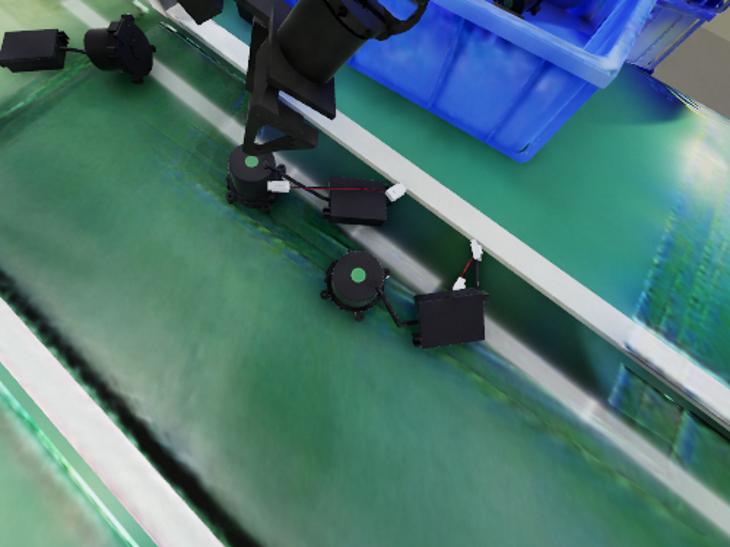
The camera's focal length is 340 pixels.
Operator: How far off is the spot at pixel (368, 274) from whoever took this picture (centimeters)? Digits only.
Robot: 36.8
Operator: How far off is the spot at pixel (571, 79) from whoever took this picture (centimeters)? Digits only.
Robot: 36.3
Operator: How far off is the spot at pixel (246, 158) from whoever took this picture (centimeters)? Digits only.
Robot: 38.4
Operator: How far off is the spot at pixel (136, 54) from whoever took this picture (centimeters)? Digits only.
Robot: 43.3
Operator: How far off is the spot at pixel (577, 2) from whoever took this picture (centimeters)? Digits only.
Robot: 55.6
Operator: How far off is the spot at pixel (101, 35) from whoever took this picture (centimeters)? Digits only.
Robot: 40.9
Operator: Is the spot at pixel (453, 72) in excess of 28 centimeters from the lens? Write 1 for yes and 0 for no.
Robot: 1
